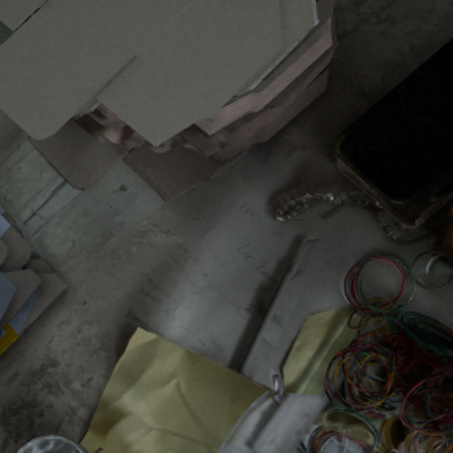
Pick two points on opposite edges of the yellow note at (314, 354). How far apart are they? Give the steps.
Physical size ≈ 8.1 cm
Opposite edges: (292, 393), (342, 306)
Size in the image = √((342 − 292)² + (393 − 306)²) = 100 px
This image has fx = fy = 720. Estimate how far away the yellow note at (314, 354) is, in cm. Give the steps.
Depth = focal length × physical size / size in the image = 720 × 8.1 / 100 = 58.3 cm
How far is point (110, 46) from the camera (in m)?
0.556
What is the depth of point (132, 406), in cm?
59.1
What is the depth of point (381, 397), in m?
0.546
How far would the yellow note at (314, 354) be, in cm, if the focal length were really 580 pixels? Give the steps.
Depth = focal length × physical size / size in the image = 580 × 8.1 / 100 = 47.0 cm
